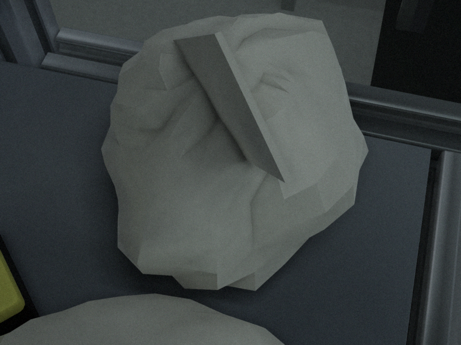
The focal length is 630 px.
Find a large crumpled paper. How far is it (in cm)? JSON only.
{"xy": [192, 138], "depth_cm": 20.8}
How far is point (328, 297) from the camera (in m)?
0.253
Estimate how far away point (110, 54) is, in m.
0.331
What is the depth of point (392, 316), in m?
0.249
